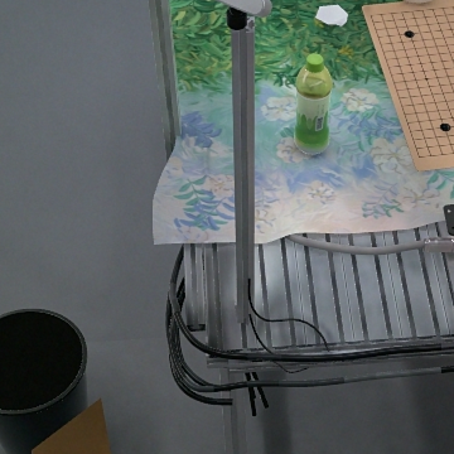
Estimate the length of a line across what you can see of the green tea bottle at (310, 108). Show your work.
Physical span ≈ 5.9 cm
Endpoints: (296, 108), (328, 110)
Span in pixels = √((328 − 296)² + (110 − 108)²) = 32 px
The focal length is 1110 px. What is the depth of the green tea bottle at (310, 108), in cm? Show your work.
Depth = focal length × physical span / span in pixels = 1110 × 5.9 / 32 = 204.7 cm
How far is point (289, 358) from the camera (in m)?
1.801
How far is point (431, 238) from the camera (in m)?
1.903
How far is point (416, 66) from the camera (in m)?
2.269
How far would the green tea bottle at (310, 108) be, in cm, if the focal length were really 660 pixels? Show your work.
Depth = focal length × physical span / span in pixels = 660 × 5.9 / 32 = 121.7 cm
